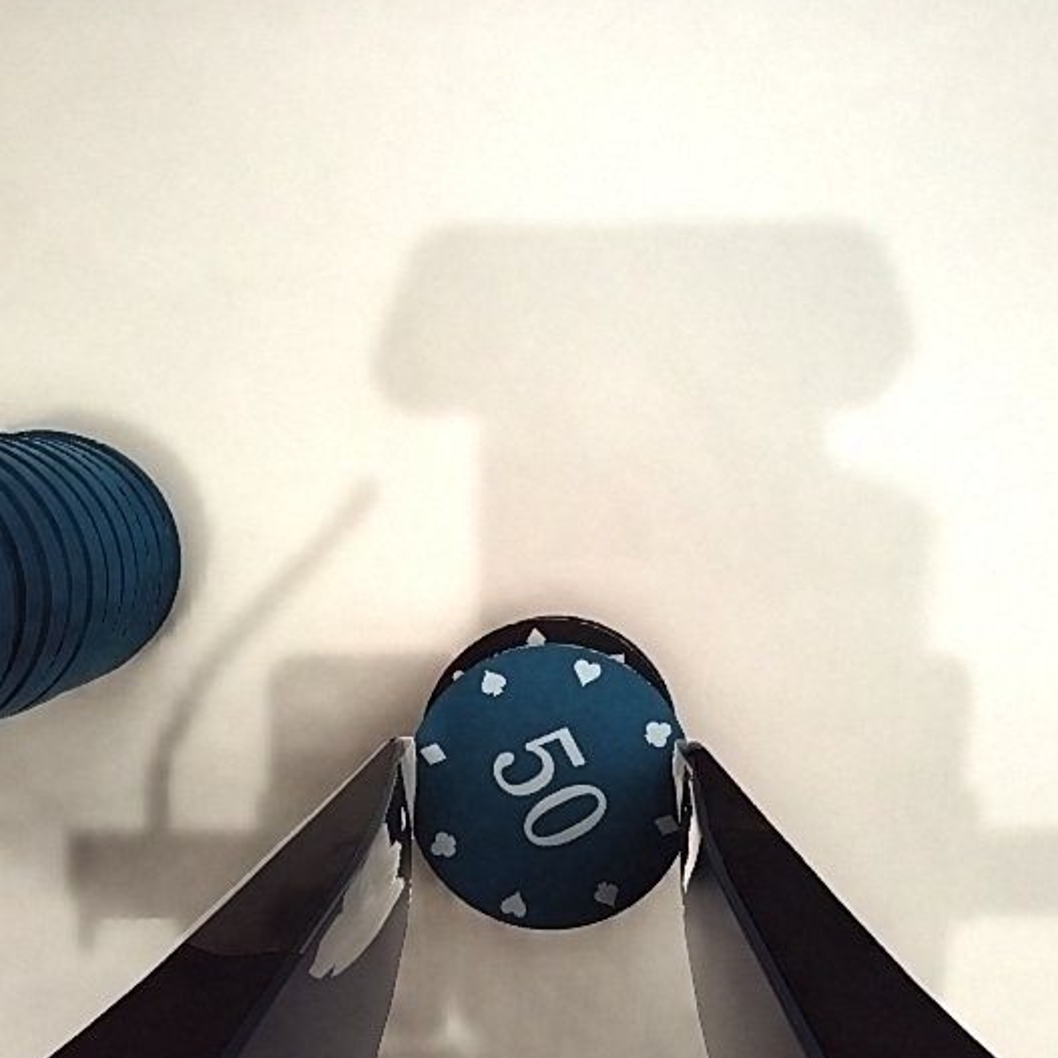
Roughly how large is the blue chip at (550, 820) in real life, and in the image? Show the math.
Physical size ~ 3.9 cm
Endpoints: (550, 642), (550, 929)
Size in pixels = 929 - 642 = 287 px
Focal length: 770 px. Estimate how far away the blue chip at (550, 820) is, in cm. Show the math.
Distance from the camera = focal length * physical size / size in pixels = 770 * 3.9 / 287 = 10.5 cm
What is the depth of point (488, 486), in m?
0.12
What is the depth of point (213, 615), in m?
0.12
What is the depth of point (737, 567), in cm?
12.4
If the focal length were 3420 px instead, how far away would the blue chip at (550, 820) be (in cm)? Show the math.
Distance from the camera = focal length * physical size / size in pixels = 3420 * 3.9 / 287 = 46.5 cm
